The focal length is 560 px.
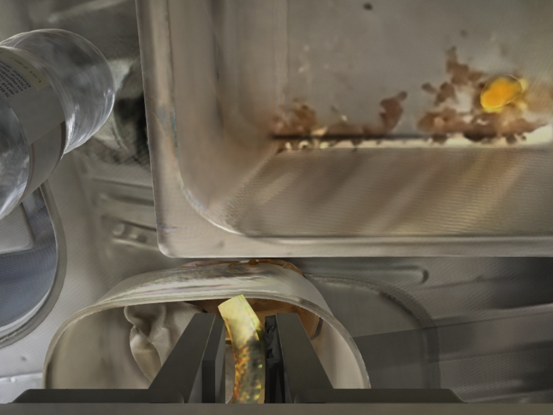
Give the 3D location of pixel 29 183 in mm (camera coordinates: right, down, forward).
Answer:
(-91, -9, 202)

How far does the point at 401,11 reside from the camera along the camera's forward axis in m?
0.308

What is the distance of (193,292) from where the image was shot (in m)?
0.282

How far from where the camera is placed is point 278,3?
0.305m

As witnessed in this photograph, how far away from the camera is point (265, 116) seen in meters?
0.328

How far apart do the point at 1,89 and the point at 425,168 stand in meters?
0.216

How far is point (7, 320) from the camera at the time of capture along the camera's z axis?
407mm

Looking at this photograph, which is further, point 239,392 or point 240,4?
point 240,4

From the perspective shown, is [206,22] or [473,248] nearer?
[473,248]

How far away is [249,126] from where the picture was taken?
1.084 ft

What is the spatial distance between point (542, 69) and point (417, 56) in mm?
71

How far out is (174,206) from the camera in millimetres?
245

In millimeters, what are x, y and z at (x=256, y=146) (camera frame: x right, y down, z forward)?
(-12, -36, 330)

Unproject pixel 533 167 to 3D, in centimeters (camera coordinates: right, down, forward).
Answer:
(14.1, -2.2, 31.3)

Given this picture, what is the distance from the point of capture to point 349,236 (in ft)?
0.829

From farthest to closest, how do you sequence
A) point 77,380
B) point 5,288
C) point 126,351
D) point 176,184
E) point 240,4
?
1. point 5,288
2. point 126,351
3. point 77,380
4. point 240,4
5. point 176,184

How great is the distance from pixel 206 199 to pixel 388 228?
0.084 meters

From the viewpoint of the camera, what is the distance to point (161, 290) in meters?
0.300

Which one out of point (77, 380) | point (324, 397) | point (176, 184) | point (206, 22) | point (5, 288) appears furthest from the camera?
point (5, 288)

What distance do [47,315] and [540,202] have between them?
12.32 inches

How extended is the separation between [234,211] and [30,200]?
29.9 centimetres

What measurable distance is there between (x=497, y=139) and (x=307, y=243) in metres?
0.152

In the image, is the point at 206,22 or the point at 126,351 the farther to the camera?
the point at 126,351
